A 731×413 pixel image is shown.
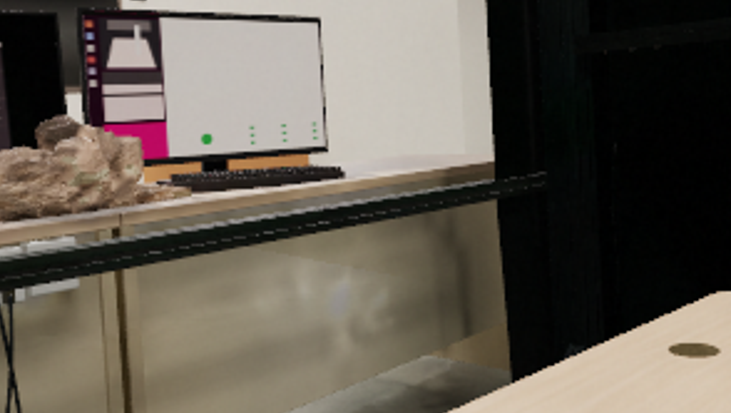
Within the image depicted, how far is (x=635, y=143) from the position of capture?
1961mm

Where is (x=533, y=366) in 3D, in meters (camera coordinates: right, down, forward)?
(0.377, 0.350, 1.762)

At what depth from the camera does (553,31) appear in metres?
1.673

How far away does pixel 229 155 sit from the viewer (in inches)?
78.30

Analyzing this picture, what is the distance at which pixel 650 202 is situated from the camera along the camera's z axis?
1.972 m

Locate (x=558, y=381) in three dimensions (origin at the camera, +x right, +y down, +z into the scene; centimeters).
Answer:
(17.4, 15.5, 71.1)

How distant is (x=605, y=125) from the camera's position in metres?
1.955

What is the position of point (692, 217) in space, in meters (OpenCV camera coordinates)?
(0.828, 0.028, 1.943)

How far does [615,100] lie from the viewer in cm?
194.3

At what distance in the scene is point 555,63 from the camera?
1.679 metres

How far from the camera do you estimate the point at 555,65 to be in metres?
1.680

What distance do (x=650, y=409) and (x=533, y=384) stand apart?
4.38 inches

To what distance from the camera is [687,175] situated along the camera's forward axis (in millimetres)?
1937
